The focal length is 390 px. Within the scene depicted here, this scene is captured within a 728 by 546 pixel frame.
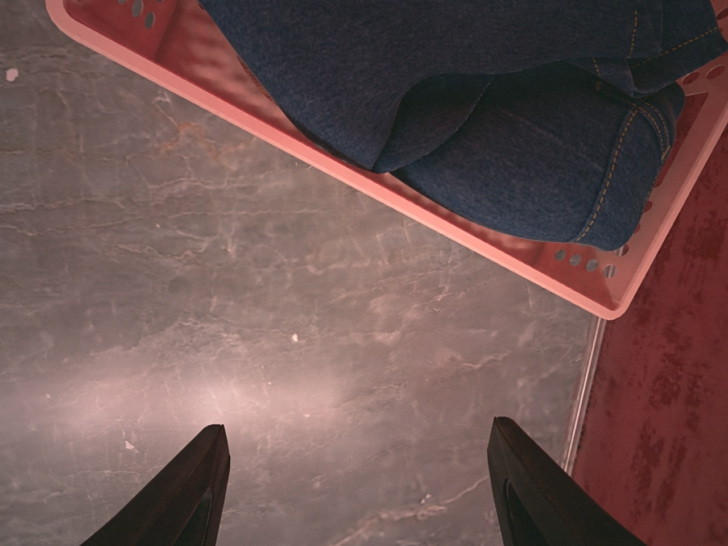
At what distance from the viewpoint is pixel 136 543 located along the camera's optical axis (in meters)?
0.063

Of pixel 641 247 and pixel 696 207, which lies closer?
pixel 641 247

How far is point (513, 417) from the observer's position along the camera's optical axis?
0.356 meters

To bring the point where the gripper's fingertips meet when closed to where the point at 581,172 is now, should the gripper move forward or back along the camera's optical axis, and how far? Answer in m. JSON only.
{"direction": "forward", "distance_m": 0.121}

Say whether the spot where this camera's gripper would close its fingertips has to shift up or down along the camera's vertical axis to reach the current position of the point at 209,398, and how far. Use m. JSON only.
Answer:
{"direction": "down", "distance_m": 0.048}

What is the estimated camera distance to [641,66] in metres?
0.230

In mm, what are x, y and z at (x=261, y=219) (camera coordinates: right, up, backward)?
(-72, 38, -271)

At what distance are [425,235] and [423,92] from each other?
0.365 feet

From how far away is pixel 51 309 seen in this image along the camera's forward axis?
0.250m

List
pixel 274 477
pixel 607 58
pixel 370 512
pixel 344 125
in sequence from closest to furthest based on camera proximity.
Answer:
pixel 344 125, pixel 607 58, pixel 274 477, pixel 370 512

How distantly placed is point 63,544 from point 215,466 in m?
0.301

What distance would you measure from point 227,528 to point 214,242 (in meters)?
0.230

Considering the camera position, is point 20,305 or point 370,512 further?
point 370,512

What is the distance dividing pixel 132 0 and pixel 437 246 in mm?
237

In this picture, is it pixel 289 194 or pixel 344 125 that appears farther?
pixel 289 194

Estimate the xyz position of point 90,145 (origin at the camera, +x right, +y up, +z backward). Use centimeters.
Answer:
(-16.8, 7.8, -23.8)

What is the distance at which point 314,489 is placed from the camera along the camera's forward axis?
0.321 meters

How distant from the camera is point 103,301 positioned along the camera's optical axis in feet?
0.841

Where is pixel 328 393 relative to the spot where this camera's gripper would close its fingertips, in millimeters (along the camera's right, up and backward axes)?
(-26, -51, -206)

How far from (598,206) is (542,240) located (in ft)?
0.120

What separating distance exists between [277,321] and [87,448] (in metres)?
0.157

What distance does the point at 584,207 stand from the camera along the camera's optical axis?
0.226 meters

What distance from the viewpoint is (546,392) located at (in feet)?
1.178

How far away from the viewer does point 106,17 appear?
181 mm

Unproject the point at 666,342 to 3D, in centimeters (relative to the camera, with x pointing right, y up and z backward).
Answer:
(28.2, -6.5, -36.2)

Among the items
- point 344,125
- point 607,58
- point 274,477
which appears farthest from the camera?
point 274,477

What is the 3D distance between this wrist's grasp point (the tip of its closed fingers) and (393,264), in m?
0.206
